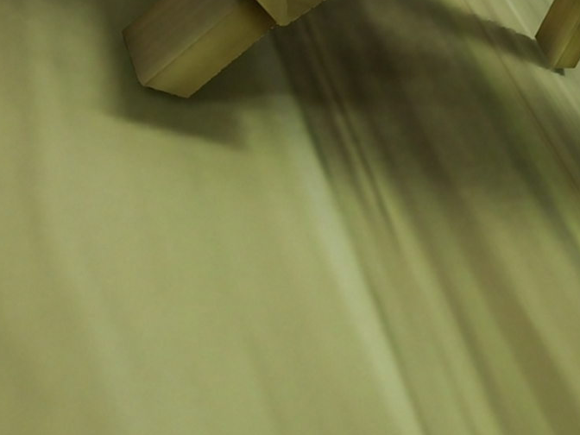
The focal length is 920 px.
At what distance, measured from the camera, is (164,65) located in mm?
179

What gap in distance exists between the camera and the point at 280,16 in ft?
0.54

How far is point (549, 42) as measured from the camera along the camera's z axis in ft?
1.09

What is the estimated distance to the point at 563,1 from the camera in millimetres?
322

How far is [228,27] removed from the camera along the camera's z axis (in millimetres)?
178

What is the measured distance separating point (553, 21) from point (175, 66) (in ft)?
0.64

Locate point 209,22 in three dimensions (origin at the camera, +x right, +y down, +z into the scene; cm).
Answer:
(-1.6, -3.8, 17.7)

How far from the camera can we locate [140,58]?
0.601 feet

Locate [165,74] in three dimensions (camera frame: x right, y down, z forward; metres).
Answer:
(-0.024, -0.028, 0.180)

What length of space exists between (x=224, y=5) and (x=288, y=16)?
17 mm

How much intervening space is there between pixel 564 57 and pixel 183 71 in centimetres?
19.1

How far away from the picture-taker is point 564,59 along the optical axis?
328 mm

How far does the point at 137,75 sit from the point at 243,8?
0.03 metres

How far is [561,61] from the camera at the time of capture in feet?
1.08

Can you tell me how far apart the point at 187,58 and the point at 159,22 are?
12 millimetres

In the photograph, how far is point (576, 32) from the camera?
31.8 cm

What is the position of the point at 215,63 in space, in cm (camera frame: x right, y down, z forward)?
(-1.5, -3.1, 18.3)
